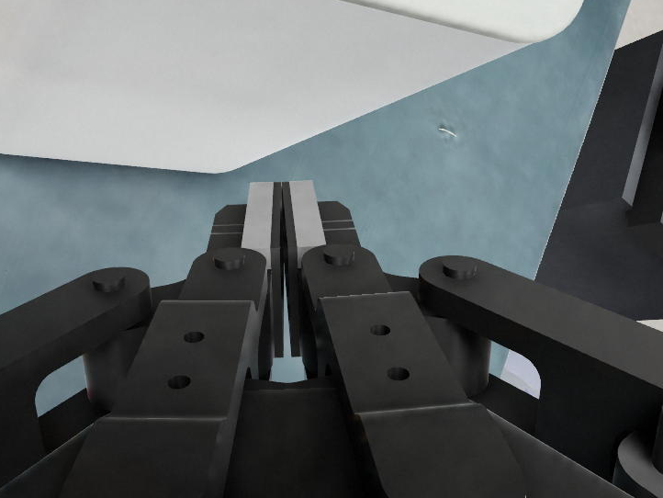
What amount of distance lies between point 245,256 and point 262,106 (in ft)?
0.291

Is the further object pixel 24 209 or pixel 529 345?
pixel 24 209

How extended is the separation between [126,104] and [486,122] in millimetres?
235

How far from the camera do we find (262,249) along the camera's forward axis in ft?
0.401

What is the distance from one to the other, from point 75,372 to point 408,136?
18.8cm

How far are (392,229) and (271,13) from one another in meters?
0.205

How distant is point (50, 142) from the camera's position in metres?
0.226

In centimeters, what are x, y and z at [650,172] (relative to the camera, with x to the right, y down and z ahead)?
(19.2, -4.7, 44.3)

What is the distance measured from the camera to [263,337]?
117mm

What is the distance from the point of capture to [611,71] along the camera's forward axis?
51.2 centimetres

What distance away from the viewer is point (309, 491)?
2.81 inches

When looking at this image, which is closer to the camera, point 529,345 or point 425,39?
point 529,345

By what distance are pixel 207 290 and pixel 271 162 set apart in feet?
0.663

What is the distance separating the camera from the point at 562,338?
0.311 feet

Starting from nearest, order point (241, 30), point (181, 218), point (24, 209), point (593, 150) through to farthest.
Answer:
1. point (241, 30)
2. point (24, 209)
3. point (181, 218)
4. point (593, 150)

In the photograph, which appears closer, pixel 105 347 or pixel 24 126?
pixel 105 347

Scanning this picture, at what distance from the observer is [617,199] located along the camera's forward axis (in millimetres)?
439

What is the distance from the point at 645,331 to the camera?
0.096 metres

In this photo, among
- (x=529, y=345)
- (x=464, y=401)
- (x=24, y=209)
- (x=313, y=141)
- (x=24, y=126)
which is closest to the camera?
(x=464, y=401)

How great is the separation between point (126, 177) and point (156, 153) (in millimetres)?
28

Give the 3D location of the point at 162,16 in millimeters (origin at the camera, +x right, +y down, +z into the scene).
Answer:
(-33, -45, 135)

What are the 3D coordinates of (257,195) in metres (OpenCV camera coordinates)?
(-0.015, -0.011, 0.145)

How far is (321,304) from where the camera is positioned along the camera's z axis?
0.304 ft
